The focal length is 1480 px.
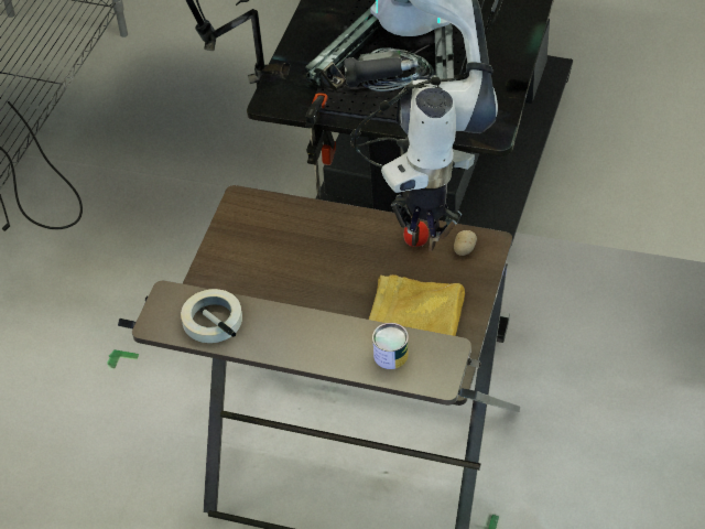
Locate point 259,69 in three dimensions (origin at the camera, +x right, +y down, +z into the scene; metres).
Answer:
(-0.211, -0.442, 3.365)

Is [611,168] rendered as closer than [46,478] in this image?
No

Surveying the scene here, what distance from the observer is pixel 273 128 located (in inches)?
172.25

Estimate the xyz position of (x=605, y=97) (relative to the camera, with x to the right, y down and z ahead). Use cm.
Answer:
(74.9, -49.5, 438.9)

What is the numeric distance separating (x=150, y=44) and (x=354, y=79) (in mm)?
1552

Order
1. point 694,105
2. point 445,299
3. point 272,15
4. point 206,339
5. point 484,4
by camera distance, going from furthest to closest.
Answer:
point 272,15 → point 694,105 → point 484,4 → point 445,299 → point 206,339

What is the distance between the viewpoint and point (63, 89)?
14.889 ft

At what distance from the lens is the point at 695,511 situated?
135.42 inches

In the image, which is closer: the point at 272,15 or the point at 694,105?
the point at 694,105

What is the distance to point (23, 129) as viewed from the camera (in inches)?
174.35

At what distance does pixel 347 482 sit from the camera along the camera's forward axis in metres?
3.543

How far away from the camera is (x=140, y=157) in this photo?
432.4 centimetres

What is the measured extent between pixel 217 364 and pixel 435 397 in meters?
0.801

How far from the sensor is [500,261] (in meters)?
3.046

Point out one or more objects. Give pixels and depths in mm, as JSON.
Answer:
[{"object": "dark grey cylinder", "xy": [389, 65], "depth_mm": 3264}, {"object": "beige potato", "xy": [464, 247], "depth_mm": 3037}]

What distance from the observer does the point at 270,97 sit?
130.49 inches

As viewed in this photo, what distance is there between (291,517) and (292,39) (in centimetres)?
112.0

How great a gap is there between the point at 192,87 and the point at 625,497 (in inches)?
73.99
